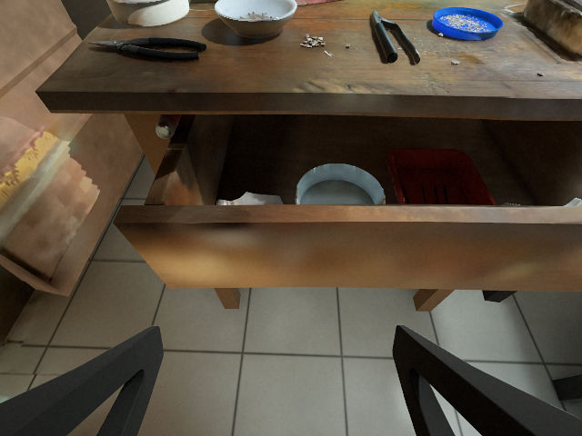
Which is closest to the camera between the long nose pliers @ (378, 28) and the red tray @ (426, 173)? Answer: long nose pliers
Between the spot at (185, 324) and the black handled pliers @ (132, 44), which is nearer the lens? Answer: black handled pliers @ (132, 44)
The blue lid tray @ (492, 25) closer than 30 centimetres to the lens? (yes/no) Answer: No
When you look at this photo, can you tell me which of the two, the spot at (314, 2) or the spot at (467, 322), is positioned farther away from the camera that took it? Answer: spot at (467, 322)
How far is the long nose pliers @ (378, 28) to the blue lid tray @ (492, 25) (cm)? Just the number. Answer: 15.9
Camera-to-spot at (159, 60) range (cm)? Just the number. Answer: 32.2
